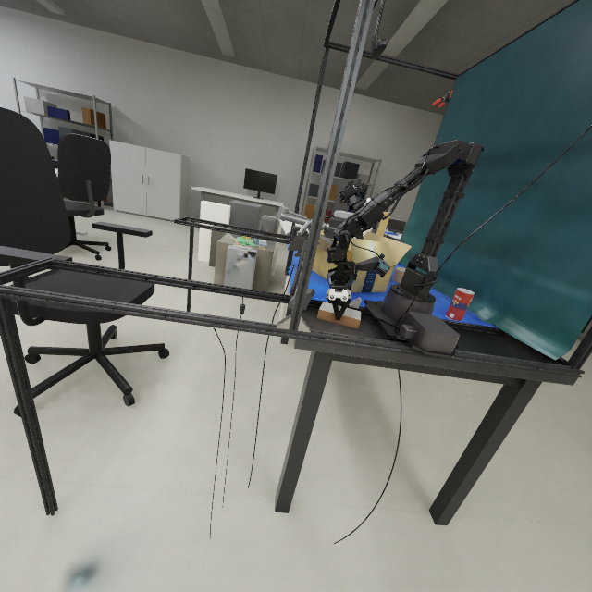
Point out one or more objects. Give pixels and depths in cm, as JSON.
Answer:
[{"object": "rectangular block", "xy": [324, 311], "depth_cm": 71.9}]

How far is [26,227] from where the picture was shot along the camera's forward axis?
109.1 cm

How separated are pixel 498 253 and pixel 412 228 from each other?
697 millimetres

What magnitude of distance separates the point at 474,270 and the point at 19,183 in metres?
1.832

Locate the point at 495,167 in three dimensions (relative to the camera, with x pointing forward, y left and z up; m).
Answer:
(1.057, -0.786, 0.505)

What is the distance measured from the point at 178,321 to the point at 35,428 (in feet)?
1.736

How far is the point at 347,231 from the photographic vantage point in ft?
2.105

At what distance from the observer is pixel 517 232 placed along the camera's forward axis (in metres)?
0.909

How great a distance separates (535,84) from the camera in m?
0.938

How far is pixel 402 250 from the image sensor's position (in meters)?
1.038

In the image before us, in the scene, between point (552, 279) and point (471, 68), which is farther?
point (471, 68)

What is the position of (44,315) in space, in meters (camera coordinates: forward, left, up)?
(0.990, 0.927, -0.073)

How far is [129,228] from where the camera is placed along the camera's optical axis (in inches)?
54.77

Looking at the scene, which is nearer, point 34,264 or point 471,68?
point 34,264

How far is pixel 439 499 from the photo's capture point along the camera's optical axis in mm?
994

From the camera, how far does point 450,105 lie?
1444 millimetres

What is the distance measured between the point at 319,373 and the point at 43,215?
4.478ft

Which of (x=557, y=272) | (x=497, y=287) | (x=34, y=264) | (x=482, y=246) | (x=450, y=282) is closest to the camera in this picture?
(x=34, y=264)
